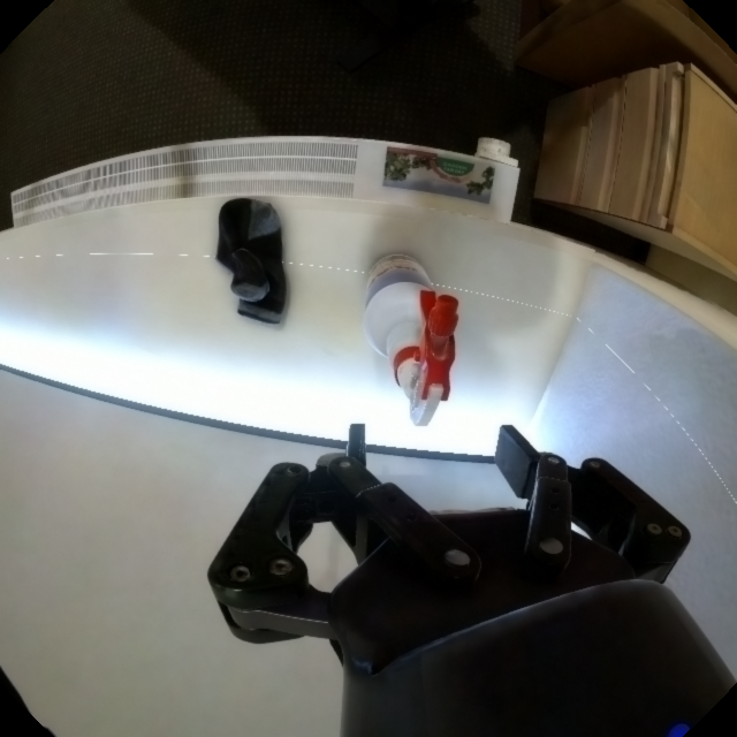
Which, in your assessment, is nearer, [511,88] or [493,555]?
[493,555]

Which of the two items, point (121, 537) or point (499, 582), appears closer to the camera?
point (499, 582)

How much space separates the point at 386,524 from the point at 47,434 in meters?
0.73

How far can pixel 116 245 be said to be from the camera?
42.7 cm

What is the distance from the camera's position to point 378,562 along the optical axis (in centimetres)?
7.2

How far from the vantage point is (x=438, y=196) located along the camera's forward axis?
0.55m

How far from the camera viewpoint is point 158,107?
2.747 ft

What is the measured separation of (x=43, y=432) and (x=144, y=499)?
31.5 cm

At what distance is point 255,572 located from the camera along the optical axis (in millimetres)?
63

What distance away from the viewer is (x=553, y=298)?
468 millimetres

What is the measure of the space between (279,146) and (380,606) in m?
0.66

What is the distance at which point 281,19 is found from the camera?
687 mm

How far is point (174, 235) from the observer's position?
0.43 metres

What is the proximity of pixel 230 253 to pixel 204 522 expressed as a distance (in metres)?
0.38

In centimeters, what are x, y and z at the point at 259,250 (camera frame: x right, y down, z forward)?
(-14.7, -16.0, 41.6)

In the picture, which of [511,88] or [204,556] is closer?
[204,556]

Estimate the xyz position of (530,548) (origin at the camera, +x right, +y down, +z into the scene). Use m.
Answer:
(0.040, 0.044, 0.067)
